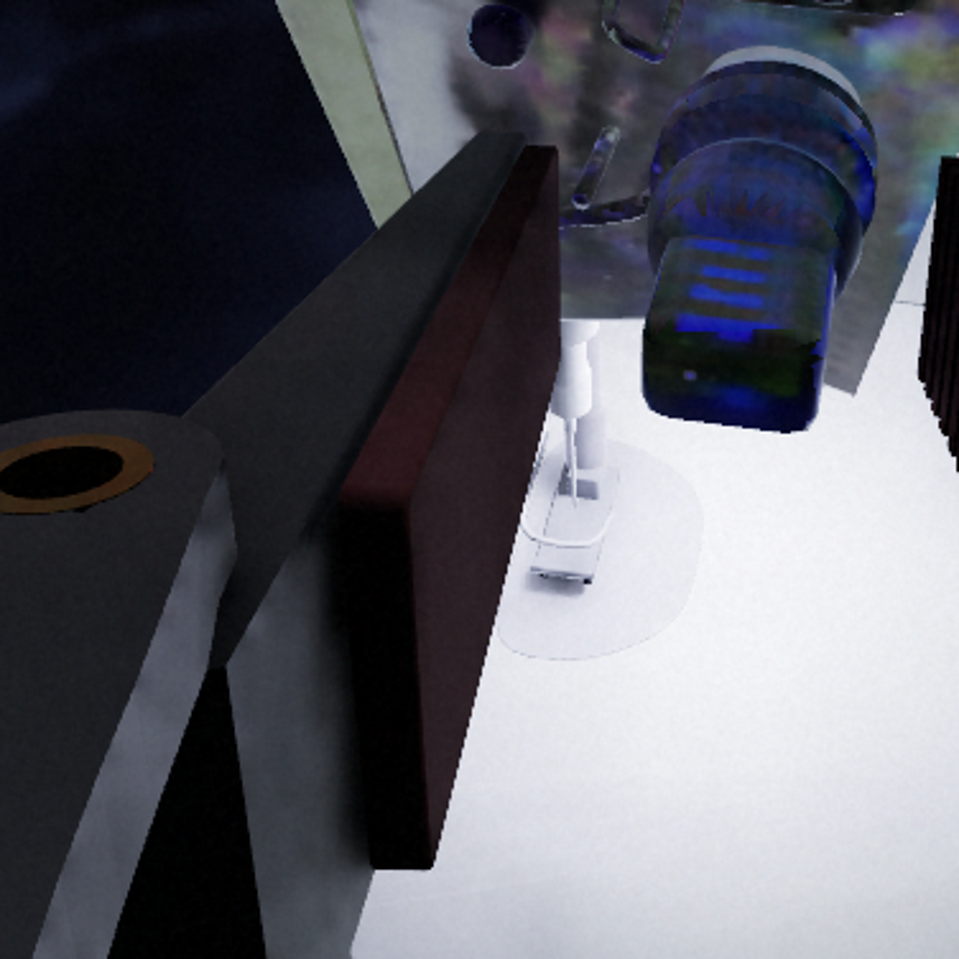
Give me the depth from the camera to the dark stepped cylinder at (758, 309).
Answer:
Its depth is about 12cm.
